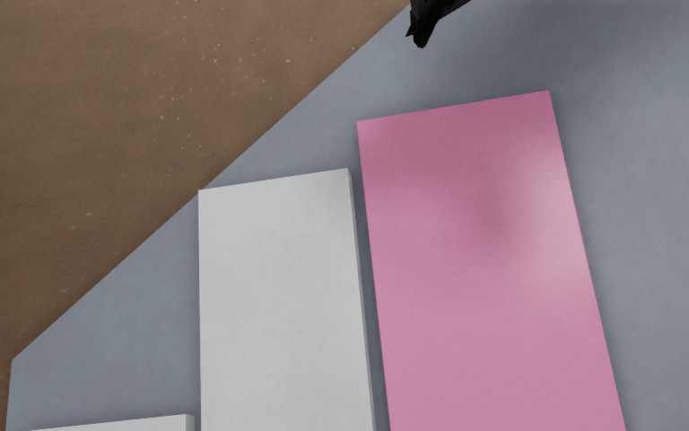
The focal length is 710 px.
Looking through the camera, the pink panel at column 463, row 219 is about 0.449 metres away.
Point column 388, row 364 has a depth from the camera of 0.425 metres.
The direct distance between the pink panel at column 463, row 219 and the long white slab at column 266, row 279 works out to 0.132 metres.
The long white slab at column 266, row 279 lies at roughly 0.457 metres from the camera.
In this image, the depth of point column 383, row 104 is roughly 0.504 metres.
By my estimate, point column 370, row 416 is 0.417 metres from the camera.
In this image, the depth of point column 328, row 311 is roughly 0.443 metres.
Measured point to point, point column 89, row 365 and point column 494, row 193 are 0.289 metres apart.
